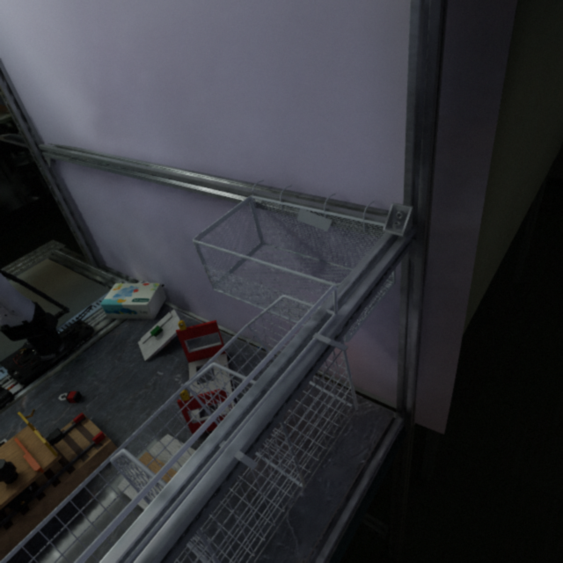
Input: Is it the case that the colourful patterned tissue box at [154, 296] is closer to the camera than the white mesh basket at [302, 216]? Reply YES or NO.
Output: NO.
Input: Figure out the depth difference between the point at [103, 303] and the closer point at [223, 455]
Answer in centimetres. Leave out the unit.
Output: 75.8
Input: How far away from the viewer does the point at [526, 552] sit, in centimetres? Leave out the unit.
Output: 121.6
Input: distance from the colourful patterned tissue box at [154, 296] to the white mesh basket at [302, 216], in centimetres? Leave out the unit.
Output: 57.6
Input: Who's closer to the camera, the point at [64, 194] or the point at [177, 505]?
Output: point at [177, 505]
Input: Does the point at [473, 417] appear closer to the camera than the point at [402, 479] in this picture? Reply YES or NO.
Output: NO.
